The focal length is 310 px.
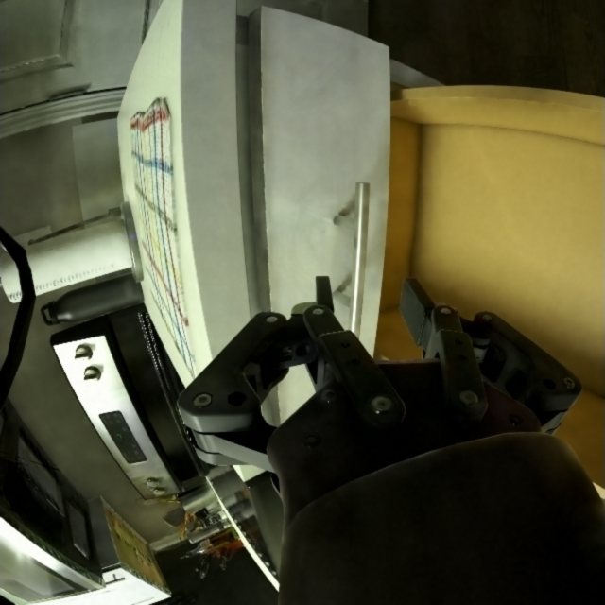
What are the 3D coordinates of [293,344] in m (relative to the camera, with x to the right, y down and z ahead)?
(-0.004, 0.017, 0.120)

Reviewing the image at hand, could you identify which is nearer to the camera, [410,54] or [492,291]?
[492,291]

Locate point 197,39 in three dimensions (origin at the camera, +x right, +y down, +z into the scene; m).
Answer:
(-0.066, -0.164, 0.133)

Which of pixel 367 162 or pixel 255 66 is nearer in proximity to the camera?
pixel 255 66

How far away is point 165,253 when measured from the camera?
261 millimetres

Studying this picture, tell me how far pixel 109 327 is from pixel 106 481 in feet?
2.421

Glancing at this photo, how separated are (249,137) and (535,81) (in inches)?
35.29

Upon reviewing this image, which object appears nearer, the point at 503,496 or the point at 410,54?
the point at 503,496

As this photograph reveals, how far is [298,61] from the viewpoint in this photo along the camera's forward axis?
0.618 ft

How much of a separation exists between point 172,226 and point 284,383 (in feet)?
0.621

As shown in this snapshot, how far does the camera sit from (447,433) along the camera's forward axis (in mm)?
70

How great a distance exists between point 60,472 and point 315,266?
1198 mm

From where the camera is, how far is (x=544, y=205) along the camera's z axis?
328 millimetres

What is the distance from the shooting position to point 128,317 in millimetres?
700

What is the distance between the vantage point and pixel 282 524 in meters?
0.397

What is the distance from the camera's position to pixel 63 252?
1.455 feet

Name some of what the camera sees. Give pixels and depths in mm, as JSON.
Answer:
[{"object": "checkered dish cloth", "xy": [168, 287], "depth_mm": 289}, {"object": "white cylinder", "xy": [131, 239], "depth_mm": 489}, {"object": "dark water bottle", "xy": [99, 296], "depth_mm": 604}]

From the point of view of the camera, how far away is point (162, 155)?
0.194 m
